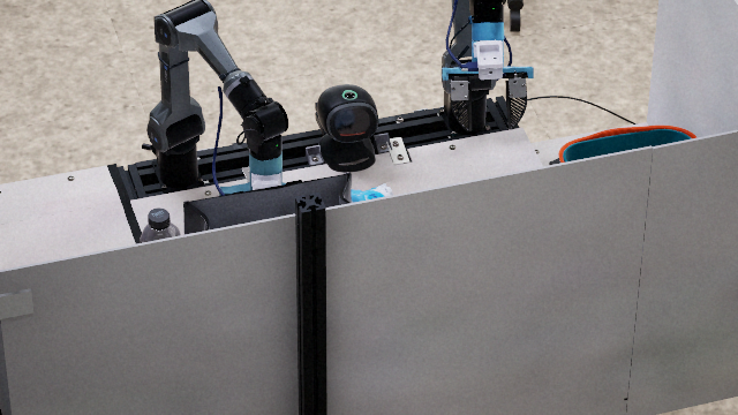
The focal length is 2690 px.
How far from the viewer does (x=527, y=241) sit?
4.495m

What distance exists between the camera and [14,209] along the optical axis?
4978 mm

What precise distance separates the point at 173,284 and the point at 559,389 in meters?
0.811

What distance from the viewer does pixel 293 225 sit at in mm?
4317

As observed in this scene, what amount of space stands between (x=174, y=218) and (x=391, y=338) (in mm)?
604

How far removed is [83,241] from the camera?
4913 millimetres

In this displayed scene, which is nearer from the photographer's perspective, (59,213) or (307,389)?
(307,389)

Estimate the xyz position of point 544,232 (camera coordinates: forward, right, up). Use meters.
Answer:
(4.493, 0.294, -0.041)

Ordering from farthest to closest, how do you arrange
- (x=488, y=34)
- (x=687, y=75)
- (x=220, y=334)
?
(x=687, y=75)
(x=488, y=34)
(x=220, y=334)

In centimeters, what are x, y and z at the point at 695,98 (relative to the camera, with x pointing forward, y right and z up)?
(510.0, 62.1, 20.7)

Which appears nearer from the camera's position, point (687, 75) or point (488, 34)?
point (488, 34)

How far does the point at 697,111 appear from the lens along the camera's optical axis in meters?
5.107

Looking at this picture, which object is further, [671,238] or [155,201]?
[155,201]

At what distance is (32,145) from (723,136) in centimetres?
233.1

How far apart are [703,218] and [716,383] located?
1.397ft

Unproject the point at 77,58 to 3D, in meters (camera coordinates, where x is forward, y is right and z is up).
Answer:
(6.588, -0.714, 0.366)

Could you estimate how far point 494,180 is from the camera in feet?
14.371

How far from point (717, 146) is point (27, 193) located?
4.376 feet

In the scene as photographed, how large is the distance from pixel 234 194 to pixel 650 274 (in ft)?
2.472

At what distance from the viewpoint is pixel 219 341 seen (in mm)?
4442

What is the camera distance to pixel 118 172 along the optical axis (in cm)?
505.7

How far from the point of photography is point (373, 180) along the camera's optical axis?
5045mm

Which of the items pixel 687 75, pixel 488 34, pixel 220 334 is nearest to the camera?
pixel 220 334
